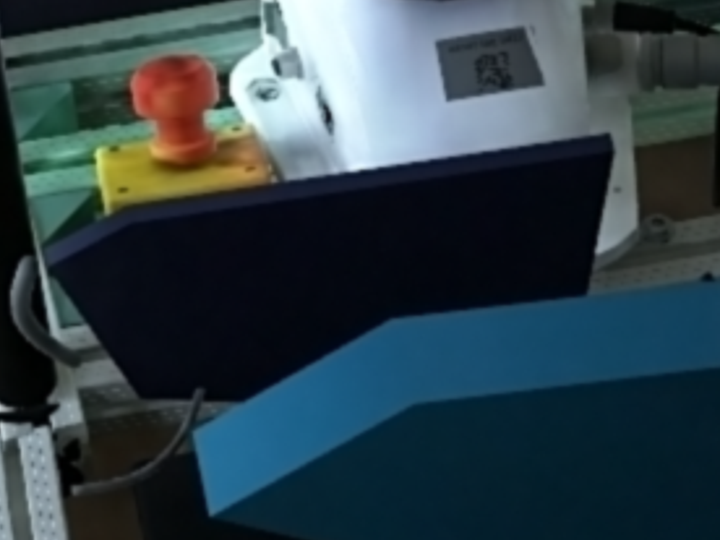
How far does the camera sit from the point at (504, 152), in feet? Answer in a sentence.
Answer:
The scene depth at the point at (504, 152) is 3.9 ft.
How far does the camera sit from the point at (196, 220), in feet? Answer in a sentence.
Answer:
The scene depth at the point at (196, 220) is 3.9 ft.
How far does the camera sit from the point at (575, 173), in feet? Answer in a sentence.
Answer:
The scene depth at the point at (575, 173) is 4.0 ft.
